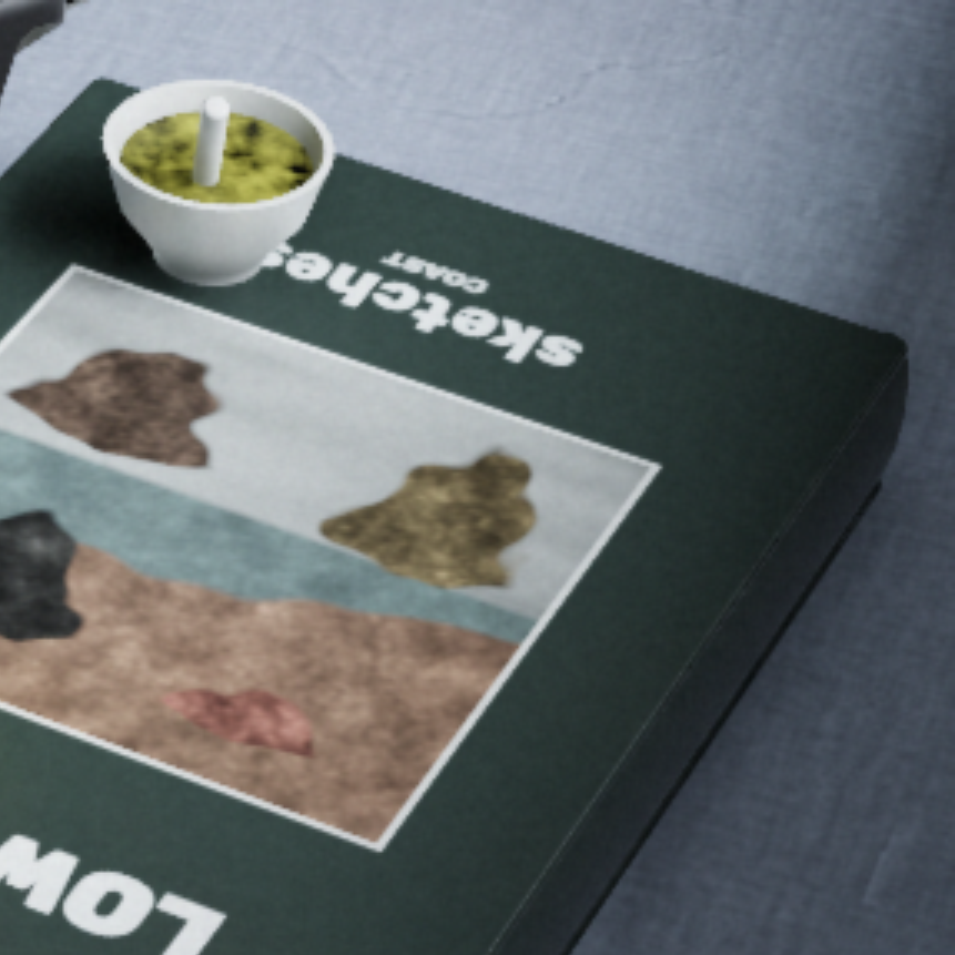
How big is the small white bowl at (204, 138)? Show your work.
Real size ≈ 3.6 cm
Edge pixels: (113, 183), (321, 183)
Size in the image = 321 − 113 = 208 px
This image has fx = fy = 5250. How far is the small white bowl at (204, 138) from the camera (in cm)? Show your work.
Distance from the camera = focal length × real size / size in the image = 5250 × 3.6 / 208 = 90.9 cm
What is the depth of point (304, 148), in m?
0.936
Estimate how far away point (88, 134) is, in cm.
97.1
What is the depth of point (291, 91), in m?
1.045
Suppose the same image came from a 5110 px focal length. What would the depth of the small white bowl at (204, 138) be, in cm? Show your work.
Distance from the camera = focal length × real size / size in the image = 5110 × 3.6 / 208 = 88.4 cm
